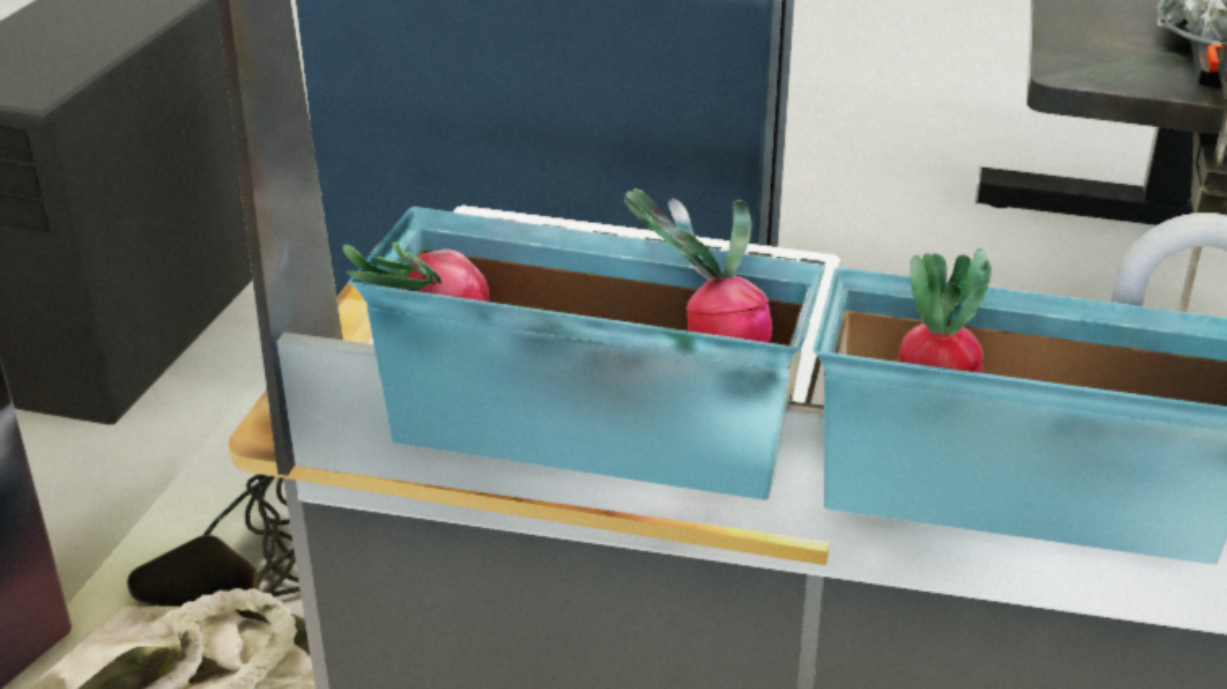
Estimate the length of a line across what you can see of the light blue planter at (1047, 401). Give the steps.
True size ≈ 14.4 cm
Opposite edges: (1029, 537), (1062, 296)
Size in pixels = √((1062 − 1029)² + (537 − 296)²) = 243 px
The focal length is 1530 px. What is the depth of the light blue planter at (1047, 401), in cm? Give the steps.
Depth = focal length × true size ÷ size in pixels = 1530 × 14.4 ÷ 243 = 90.7 cm
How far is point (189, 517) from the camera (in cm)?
176.1
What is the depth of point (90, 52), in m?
1.80
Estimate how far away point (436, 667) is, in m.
1.08
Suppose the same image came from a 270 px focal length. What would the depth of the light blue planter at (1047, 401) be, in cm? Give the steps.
Depth = focal length × true size ÷ size in pixels = 270 × 14.4 ÷ 243 = 16.0 cm
